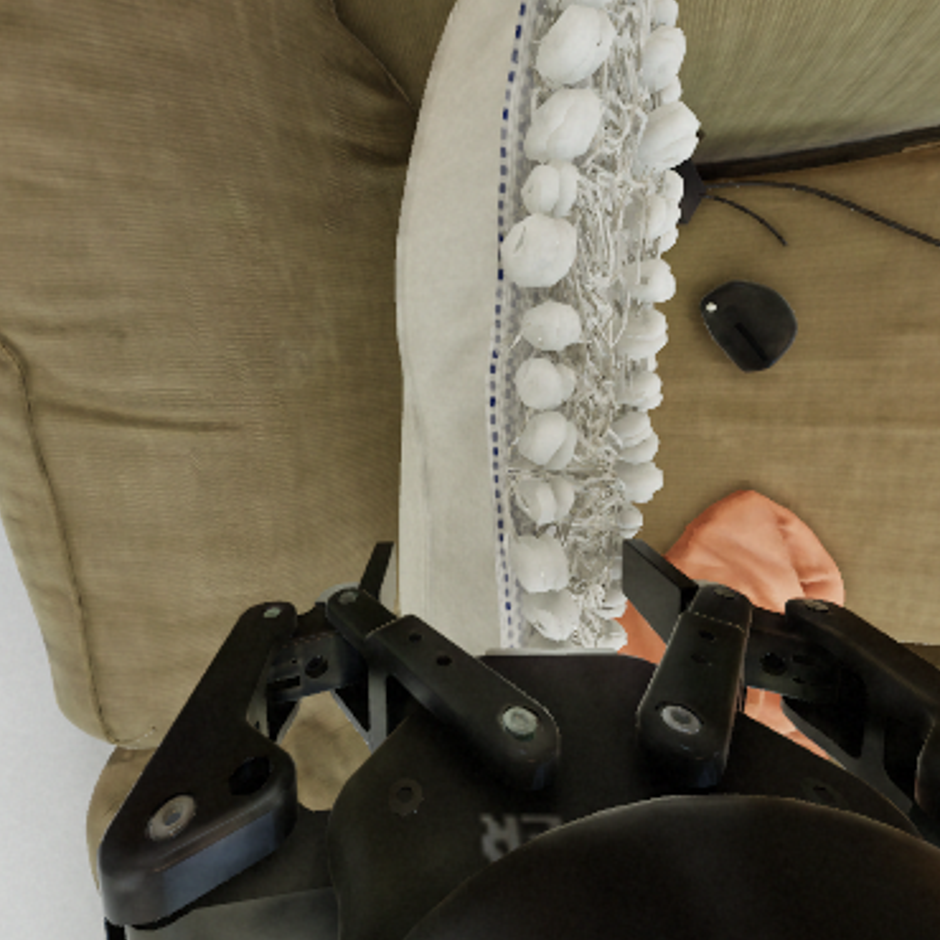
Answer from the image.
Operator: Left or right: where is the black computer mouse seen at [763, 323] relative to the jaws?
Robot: To reach the black computer mouse seen at [763, 323], the hand has to go right.
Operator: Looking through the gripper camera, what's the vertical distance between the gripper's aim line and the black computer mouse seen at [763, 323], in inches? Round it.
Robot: Seen from the wrist camera, the black computer mouse seen at [763, 323] sits off the gripper axis vertically, at 5 in up.
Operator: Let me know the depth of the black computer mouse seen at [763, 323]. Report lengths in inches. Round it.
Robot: The distance from the camera to the black computer mouse seen at [763, 323] comes out to 16 in.
